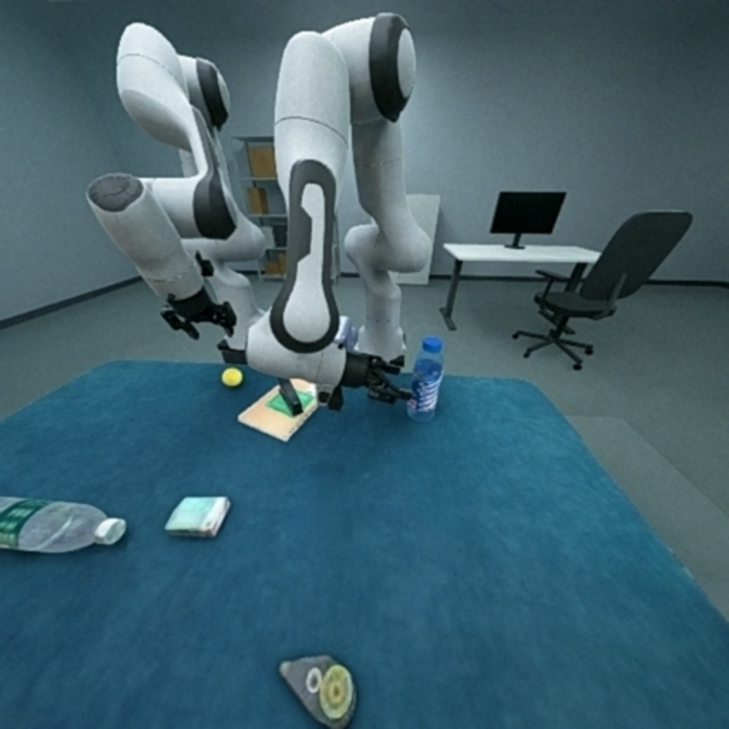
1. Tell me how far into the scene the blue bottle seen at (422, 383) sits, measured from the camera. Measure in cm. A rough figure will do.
56 cm
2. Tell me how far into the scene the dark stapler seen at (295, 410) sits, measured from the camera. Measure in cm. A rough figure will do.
62 cm
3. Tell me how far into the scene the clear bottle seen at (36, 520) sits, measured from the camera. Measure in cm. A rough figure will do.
37 cm
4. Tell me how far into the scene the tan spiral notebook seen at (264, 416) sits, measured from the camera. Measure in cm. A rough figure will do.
63 cm
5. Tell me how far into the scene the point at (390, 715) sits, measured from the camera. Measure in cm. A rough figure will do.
27 cm
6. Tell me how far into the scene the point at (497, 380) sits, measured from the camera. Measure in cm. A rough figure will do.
77 cm
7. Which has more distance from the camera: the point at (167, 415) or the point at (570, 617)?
The point at (167, 415)
